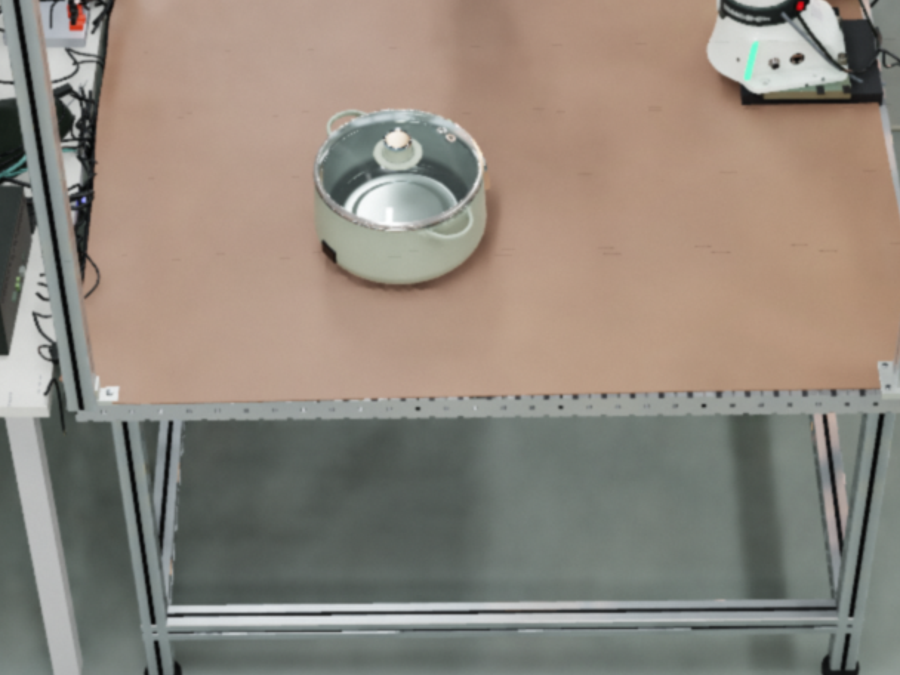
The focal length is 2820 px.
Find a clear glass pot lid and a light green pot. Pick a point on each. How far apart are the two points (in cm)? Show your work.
Clear glass pot lid: at (397, 157), depth ≈ 400.4 cm
Light green pot: at (437, 250), depth ≈ 400.9 cm
Gap in the image plane ≈ 14.4 cm
Depth gap = 400.9 − 400.4 = 0.5 cm
Distance = √(gap in the image plane² + depth gap²) = √(14.4² + 0.5²) = 14.4 cm
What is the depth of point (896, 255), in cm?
410.4
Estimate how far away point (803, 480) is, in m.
4.76
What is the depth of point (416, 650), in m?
4.53
